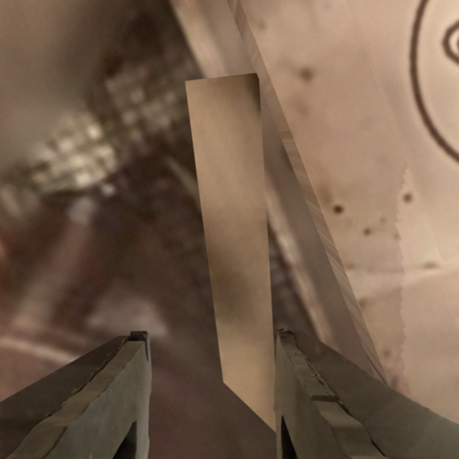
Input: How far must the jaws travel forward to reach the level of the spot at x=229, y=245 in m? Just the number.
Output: 0.011
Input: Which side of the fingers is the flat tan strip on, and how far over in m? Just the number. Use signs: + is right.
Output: +0.006
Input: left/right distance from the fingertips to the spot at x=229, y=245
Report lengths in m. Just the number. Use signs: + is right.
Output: +0.003
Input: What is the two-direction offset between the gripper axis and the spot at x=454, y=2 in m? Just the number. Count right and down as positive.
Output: (+0.033, -0.054)
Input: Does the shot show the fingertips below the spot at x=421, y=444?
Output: no
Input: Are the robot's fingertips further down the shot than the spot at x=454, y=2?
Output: yes
